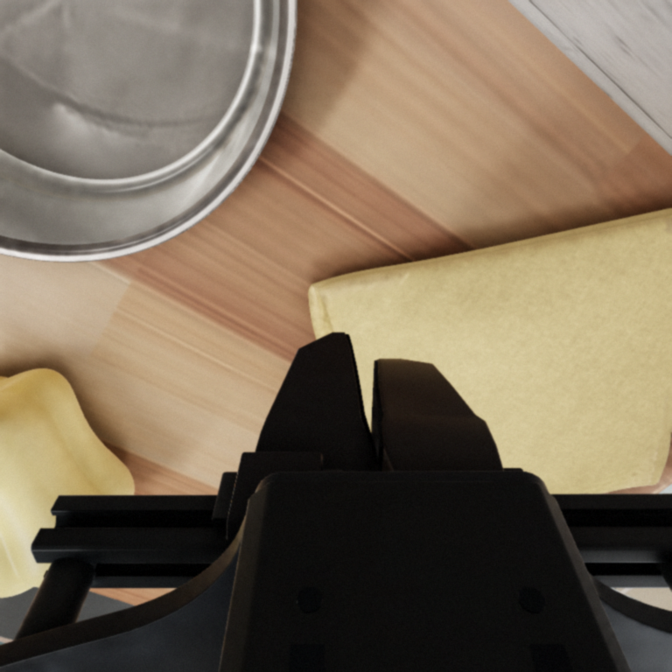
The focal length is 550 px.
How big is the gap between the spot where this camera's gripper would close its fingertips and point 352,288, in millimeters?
34

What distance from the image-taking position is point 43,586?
76 mm

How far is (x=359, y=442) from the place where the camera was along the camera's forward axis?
0.090 m

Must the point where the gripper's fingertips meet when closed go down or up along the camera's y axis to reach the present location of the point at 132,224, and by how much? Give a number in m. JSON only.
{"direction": "up", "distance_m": 0.035}

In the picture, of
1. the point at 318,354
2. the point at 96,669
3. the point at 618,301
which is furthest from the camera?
the point at 618,301

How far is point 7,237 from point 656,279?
0.162m

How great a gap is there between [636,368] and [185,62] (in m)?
0.151

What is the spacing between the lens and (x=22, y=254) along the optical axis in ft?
0.379

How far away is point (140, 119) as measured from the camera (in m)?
0.129

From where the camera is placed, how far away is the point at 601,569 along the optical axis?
84mm

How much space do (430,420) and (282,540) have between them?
0.050 m

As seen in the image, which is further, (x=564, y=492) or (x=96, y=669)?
(x=564, y=492)

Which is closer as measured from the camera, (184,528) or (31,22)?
(184,528)

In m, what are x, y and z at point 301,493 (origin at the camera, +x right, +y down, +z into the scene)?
(-0.003, 0.014, 0.048)

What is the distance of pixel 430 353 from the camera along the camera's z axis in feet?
0.528

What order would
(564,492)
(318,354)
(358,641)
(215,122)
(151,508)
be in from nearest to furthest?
(358,641) → (151,508) → (318,354) → (215,122) → (564,492)

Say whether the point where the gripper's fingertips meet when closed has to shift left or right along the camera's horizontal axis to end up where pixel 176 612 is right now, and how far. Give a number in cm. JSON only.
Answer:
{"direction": "left", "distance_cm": 2.3}

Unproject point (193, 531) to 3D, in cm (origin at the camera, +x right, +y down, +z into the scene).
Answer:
(-2.1, 2.9, 8.1)

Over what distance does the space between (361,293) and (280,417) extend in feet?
0.205

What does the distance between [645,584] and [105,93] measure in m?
0.144

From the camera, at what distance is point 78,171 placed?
13.5cm

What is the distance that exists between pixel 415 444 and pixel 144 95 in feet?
0.333

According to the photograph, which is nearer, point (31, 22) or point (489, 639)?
point (489, 639)

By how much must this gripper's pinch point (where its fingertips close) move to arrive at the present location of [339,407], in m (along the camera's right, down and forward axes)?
(-0.005, 0.002, -0.026)

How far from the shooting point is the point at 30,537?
14.4cm

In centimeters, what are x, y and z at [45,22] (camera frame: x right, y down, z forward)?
(-6.3, -6.8, 11.8)

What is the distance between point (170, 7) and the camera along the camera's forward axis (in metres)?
0.118
